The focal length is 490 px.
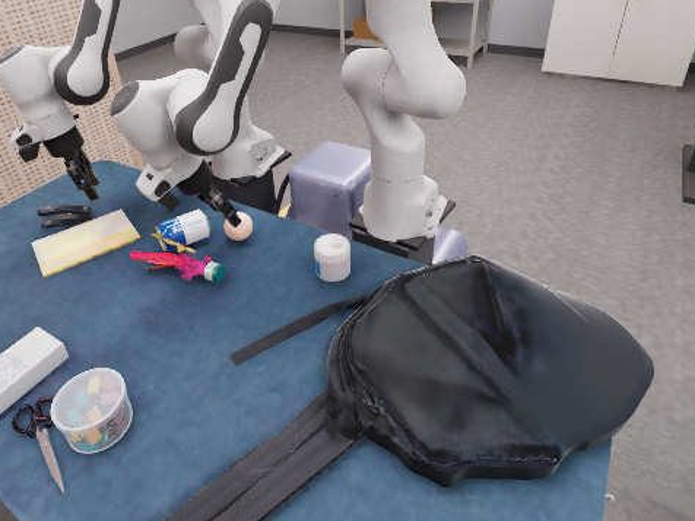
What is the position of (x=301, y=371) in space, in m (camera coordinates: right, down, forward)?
(-0.082, 0.168, 0.834)

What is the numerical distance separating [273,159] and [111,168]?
1.576 feet

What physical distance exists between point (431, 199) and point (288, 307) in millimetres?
410

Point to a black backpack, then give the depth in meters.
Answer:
(505, 342), 0.785 meters

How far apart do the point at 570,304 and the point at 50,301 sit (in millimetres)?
959

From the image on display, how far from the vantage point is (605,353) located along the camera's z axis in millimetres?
802

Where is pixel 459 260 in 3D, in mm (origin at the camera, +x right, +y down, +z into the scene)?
(189, -13, 899)

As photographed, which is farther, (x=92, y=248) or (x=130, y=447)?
(x=92, y=248)

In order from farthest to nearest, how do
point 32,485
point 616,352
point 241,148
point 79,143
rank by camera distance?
point 241,148, point 79,143, point 616,352, point 32,485

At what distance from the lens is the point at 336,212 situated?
4.225 feet

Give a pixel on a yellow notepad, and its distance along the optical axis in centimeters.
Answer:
(69, 245), 107.3 centimeters

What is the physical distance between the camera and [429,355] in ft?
2.518

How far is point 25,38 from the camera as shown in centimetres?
139.6

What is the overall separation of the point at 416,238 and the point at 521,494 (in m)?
0.517

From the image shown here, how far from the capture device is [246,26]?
65.9 cm

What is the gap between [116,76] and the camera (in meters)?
1.747

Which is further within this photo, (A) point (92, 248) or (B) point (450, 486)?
(A) point (92, 248)

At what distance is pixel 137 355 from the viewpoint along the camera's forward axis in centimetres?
85.5

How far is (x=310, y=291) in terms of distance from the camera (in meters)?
0.973
